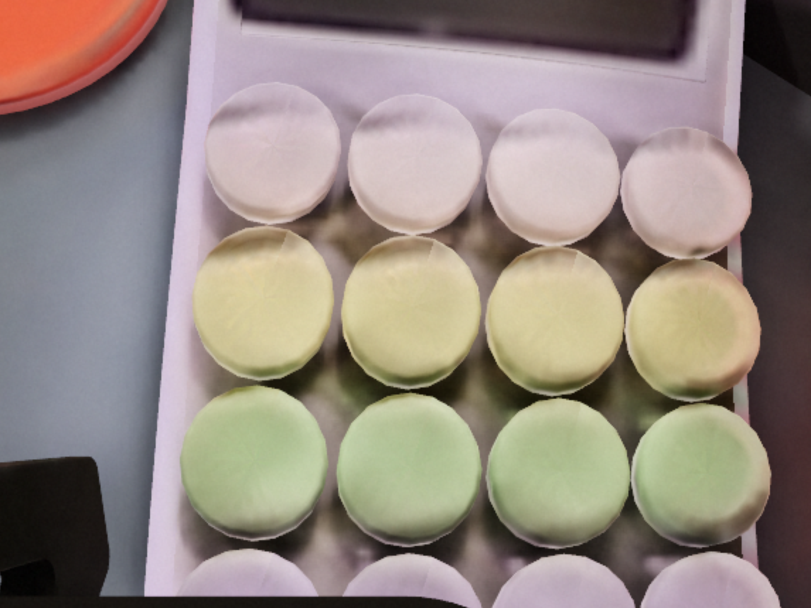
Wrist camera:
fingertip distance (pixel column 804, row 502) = 7.4cm
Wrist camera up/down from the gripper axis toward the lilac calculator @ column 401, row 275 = Up
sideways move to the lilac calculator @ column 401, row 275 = Left 1.1cm
